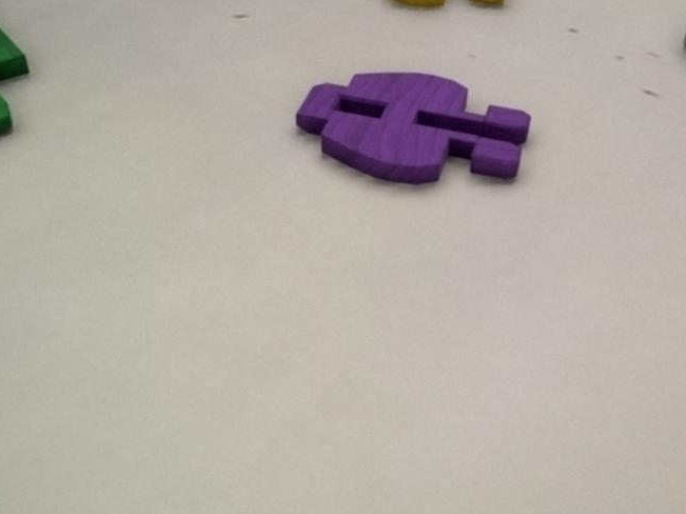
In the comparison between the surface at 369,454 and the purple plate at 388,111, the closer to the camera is the surface at 369,454.
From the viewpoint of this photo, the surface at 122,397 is 233 mm away.
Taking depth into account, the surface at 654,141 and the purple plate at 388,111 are 87 mm apart.
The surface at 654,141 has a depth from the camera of 309 mm.
